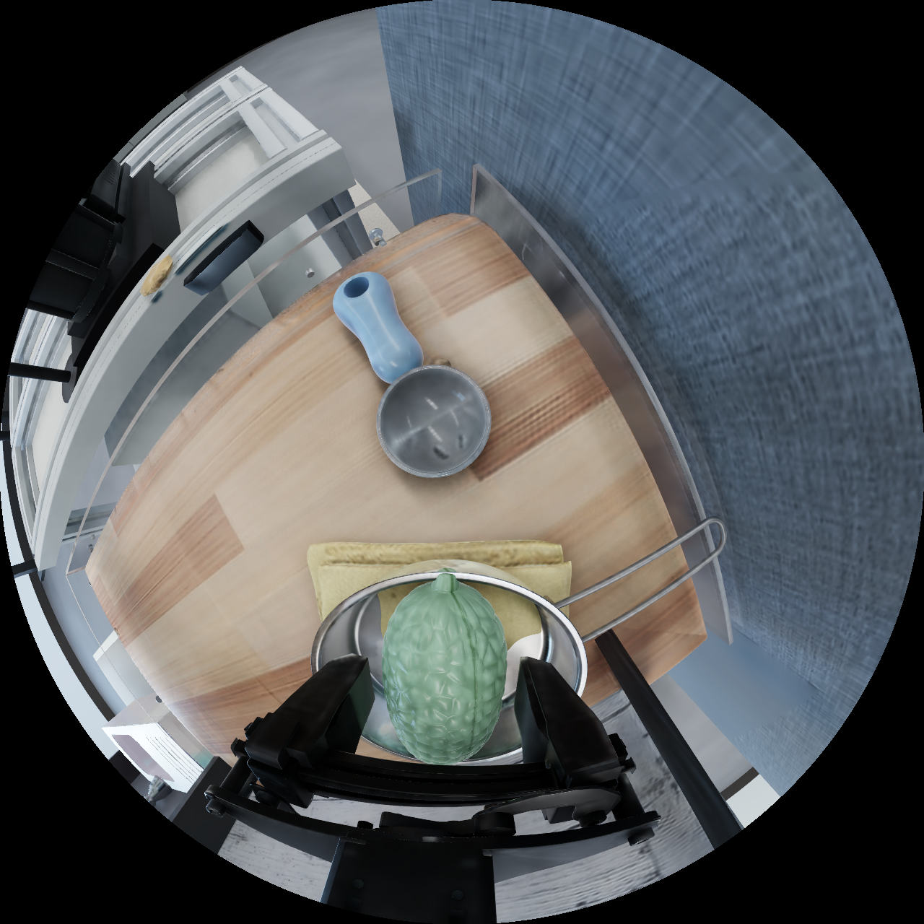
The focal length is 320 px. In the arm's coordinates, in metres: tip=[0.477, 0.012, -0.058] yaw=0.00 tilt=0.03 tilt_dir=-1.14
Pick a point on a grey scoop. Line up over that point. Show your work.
Grey scoop: pixel (424, 409)
Spot straight below the gripper: (444, 647)
Offset right in the picture: about -0.007 m
Offset up in the picture: about 0.093 m
Picture right, in the arm's axes = (cos(yaw), sin(yaw)) = (cos(0.00), sin(0.00)) = (1.000, 0.000)
Picture up, in the arm's axes = (-sin(yaw), cos(yaw)) = (0.000, 1.000)
Move = offset right * picture right + offset up * picture up = -0.007 * (1.000, 0.000) + 0.093 * (0.000, 1.000) = (-0.007, 0.093) m
New position = tip + move = (0.477, 0.012) + (-0.007, 0.093) = (0.470, 0.105) m
Distance to move = sqrt((-0.007)^2 + 0.093^2) = 0.093 m
Lined up to begin with (within 0.02 m)? 0.093 >= 0.02, so no
